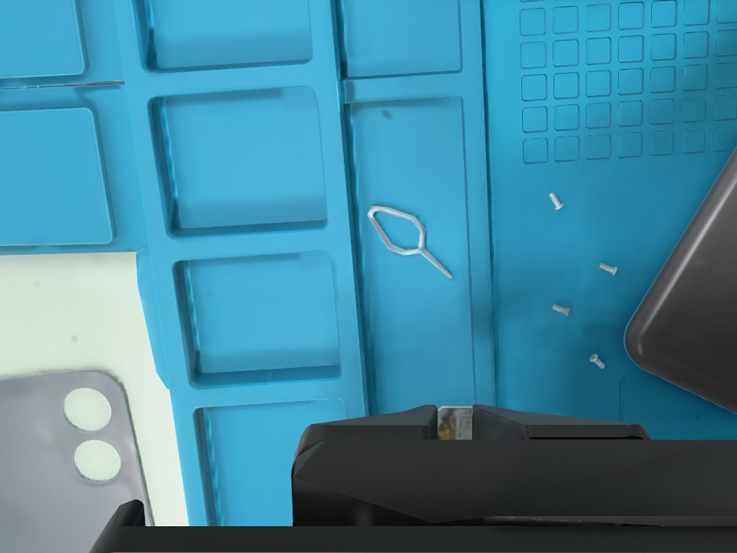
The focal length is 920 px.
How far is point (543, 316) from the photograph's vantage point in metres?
0.244

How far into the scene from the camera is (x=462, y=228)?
0.781 feet

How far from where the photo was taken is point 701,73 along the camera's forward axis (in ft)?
0.742

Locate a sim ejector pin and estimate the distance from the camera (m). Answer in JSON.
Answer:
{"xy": [413, 219], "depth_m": 0.236}

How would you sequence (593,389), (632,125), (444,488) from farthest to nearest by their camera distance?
(593,389) → (632,125) → (444,488)

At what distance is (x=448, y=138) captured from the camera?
0.760 ft

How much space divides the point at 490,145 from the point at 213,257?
7.5cm

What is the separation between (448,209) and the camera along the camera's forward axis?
23.7cm

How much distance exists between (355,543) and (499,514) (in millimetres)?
22

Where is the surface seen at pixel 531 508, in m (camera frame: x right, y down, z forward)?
(0.022, 0.031, 0.123)

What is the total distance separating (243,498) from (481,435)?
0.321 ft

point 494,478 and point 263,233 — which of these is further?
point 263,233

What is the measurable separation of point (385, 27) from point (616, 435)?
0.415 feet

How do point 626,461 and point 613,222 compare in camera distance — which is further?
point 613,222

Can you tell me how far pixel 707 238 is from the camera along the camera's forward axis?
0.231 meters

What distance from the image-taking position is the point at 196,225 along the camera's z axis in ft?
0.788

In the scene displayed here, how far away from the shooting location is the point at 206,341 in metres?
0.249

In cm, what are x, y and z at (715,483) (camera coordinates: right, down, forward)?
(4.7, 2.8, 12.3)
